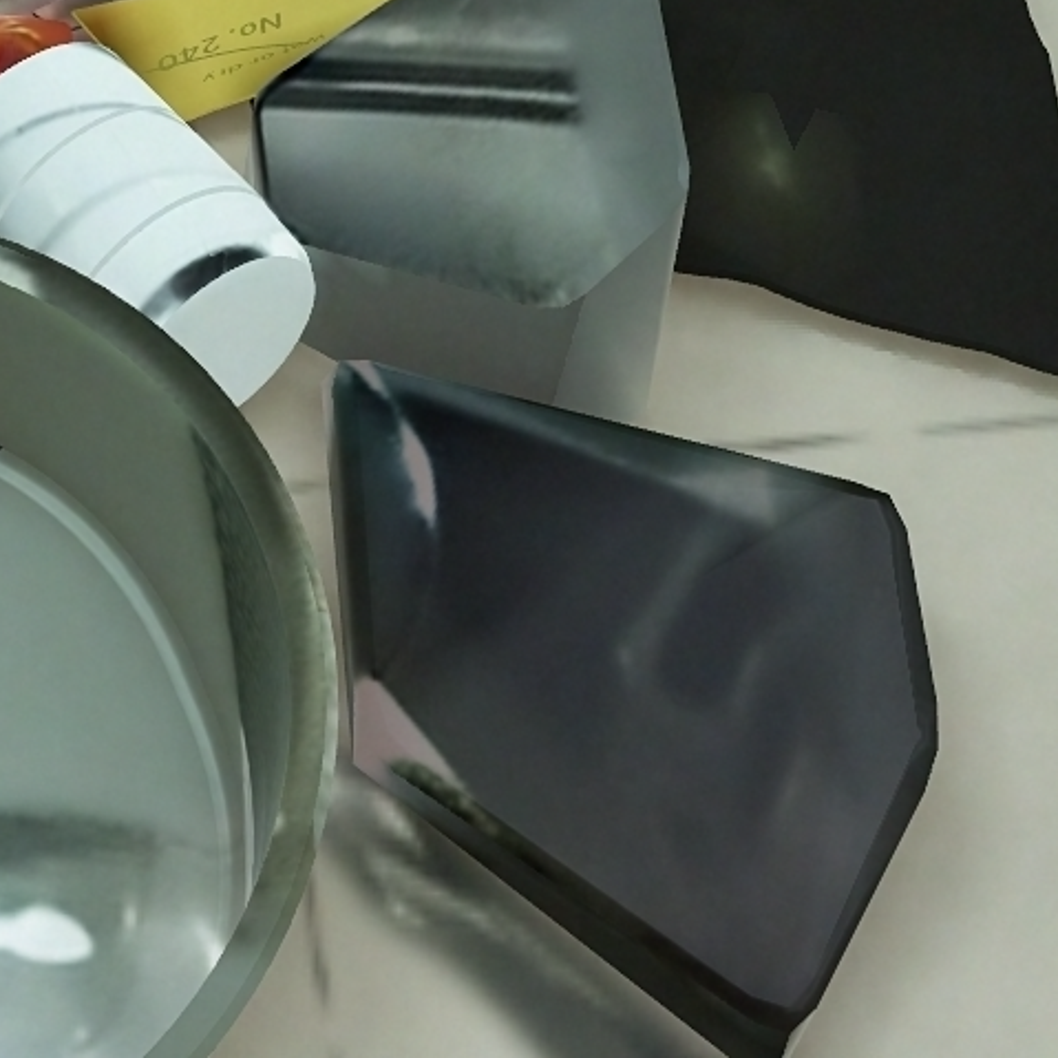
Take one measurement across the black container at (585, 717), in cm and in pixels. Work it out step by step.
Actual size ≈ 15.2 cm
Endpoints: (345, 657), (920, 801)
Apparent size = sqrt((920 - 345)^2 + (801 - 657)^2) = 593 px
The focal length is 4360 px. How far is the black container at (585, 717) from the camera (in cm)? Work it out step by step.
Depth = focal length * actual size / apparent size = 4360 * 15.2 / 593 = 111.8 cm
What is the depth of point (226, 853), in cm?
112.5
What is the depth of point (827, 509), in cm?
111.8
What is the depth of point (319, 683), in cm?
104.9
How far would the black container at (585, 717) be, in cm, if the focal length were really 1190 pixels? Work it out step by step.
Depth = focal length * actual size / apparent size = 1190 * 15.2 / 593 = 30.5 cm
